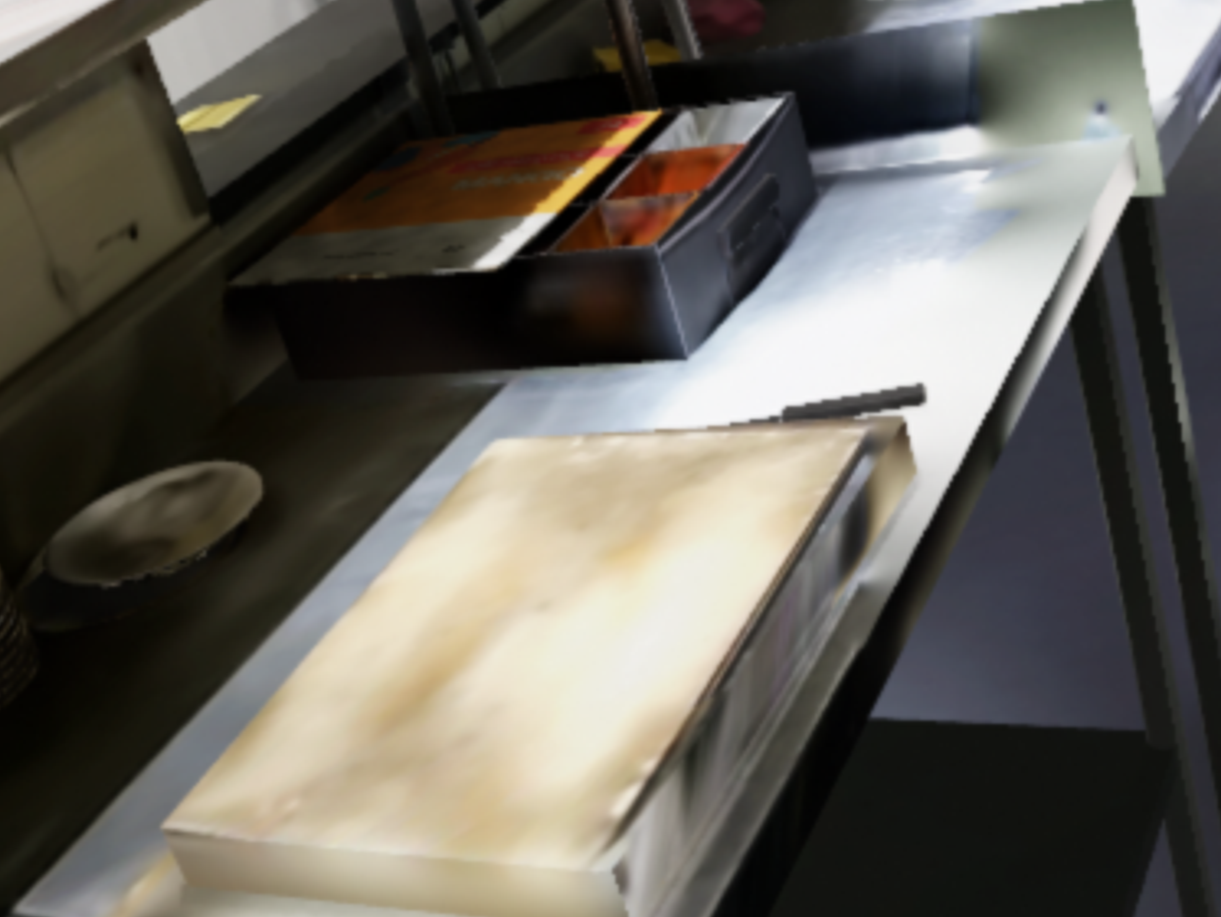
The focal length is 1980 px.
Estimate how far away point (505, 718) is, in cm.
115.2
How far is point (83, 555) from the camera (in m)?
1.602
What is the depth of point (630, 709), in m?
1.122
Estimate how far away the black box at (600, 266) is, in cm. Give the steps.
Physical size ≈ 46.0 cm
Edge pixels: (348, 379), (811, 173)
Apparent size = sqrt((811 - 348)^2 + (379 - 173)^2) = 507 px
Distance = focal length * physical size / apparent size = 1980 * 46.0 / 507 = 179.6 cm
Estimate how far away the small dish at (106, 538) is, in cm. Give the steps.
Physical size ≈ 18.5 cm
Edge pixels: (49, 579), (258, 474)
Apparent size = sqrt((258 - 49)^2 + (579 - 474)^2) = 234 px
Distance = focal length * physical size / apparent size = 1980 * 18.5 / 234 = 156.5 cm
